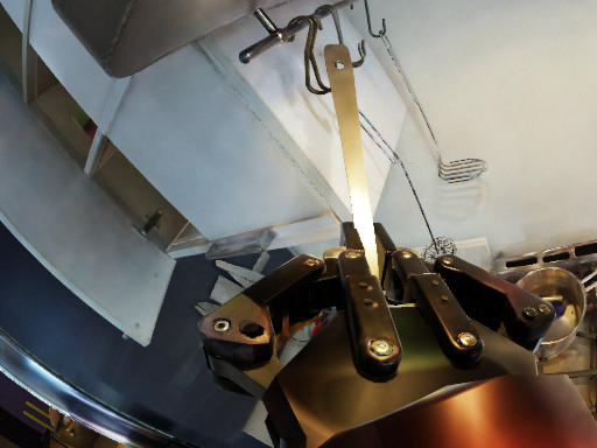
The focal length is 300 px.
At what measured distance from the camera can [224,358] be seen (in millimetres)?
81

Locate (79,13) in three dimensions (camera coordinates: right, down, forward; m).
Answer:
(-0.079, -0.076, 0.068)

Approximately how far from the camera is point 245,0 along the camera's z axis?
139 millimetres

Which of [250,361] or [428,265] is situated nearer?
[250,361]

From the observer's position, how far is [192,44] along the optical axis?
0.24m

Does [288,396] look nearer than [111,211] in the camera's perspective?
Yes

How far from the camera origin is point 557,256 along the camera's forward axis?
0.52 metres

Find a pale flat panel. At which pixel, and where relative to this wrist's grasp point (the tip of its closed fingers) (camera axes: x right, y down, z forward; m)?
(157, 131), offset (-0.227, -0.135, 0.195)

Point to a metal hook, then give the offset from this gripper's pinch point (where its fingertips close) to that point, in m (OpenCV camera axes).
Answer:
(306, 51), offset (-0.029, -0.148, 0.046)

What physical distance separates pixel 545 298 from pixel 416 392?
0.69m

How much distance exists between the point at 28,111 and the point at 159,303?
0.61 m

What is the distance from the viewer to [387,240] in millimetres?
142

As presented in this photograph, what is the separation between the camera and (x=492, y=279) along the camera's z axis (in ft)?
0.34

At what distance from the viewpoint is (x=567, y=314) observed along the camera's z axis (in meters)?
0.43

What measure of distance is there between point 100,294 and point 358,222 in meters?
0.55

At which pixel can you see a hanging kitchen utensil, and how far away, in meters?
(436, 141), 0.438 meters

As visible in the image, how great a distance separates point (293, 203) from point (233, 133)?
11.1cm

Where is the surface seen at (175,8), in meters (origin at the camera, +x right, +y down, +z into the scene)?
(-0.047, -0.082, 0.087)

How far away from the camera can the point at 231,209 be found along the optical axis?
17.09 inches

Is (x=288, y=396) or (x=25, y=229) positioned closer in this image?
(x=288, y=396)
